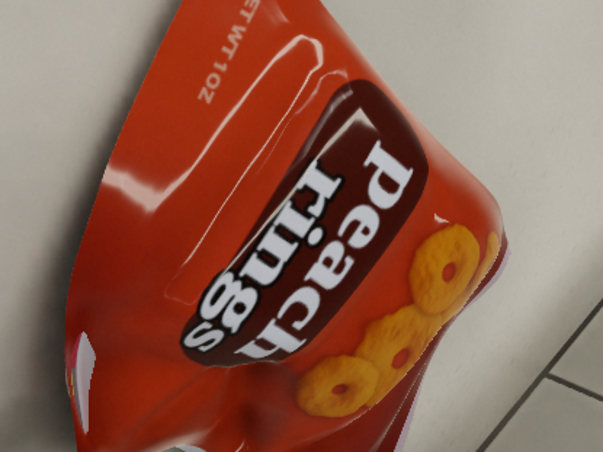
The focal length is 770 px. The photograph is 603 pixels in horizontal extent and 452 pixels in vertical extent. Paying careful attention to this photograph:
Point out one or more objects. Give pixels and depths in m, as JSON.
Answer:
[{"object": "red snack bag", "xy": [311, 180], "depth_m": 0.169}]

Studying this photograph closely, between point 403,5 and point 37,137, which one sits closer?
point 37,137

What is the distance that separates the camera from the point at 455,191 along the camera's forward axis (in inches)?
7.76

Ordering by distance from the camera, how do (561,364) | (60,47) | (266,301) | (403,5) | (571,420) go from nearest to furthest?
(60,47), (266,301), (403,5), (571,420), (561,364)

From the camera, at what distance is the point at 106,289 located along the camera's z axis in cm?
15.8

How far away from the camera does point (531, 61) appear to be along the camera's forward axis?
33.6cm

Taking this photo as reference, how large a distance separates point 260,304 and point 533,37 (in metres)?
0.215

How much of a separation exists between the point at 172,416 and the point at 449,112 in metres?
0.164

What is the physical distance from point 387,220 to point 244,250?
0.034 meters

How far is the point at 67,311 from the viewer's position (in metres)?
0.149

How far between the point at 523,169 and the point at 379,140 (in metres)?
0.215

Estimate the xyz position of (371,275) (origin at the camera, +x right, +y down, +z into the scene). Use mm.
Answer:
(16, 12, 181)

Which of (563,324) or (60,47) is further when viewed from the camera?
(563,324)

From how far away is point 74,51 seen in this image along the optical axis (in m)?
0.153

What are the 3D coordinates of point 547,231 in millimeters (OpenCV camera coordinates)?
(134, 3, 427)

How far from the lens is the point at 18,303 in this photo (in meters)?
0.160

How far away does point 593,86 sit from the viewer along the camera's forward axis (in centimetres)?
41.1

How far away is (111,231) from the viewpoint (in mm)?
157
